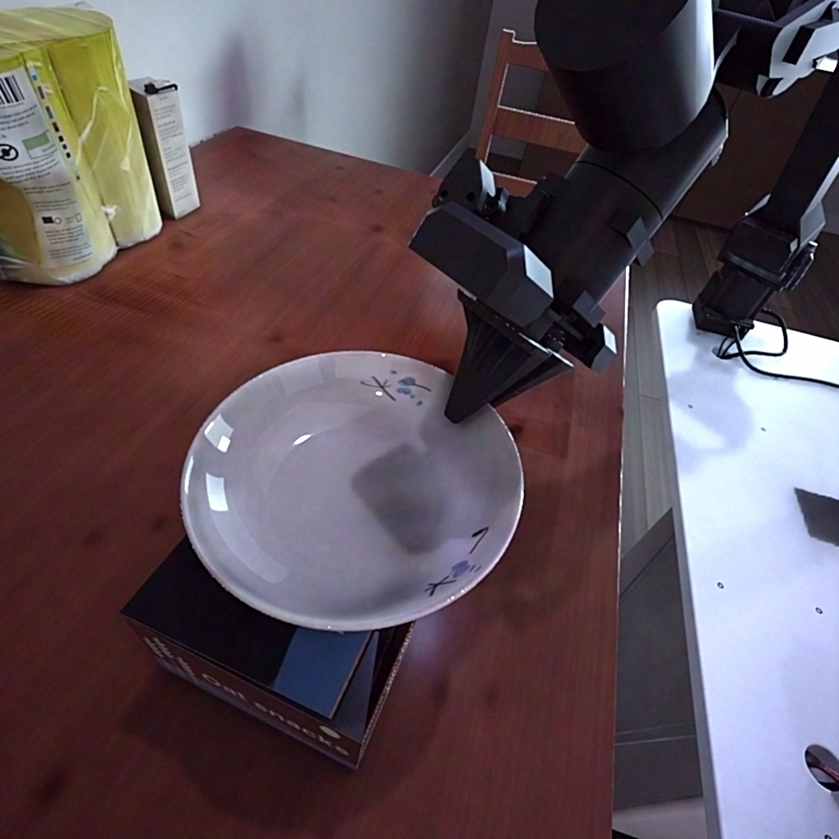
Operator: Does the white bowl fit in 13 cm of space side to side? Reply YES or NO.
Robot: NO
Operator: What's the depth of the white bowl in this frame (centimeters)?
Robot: 25.8 cm
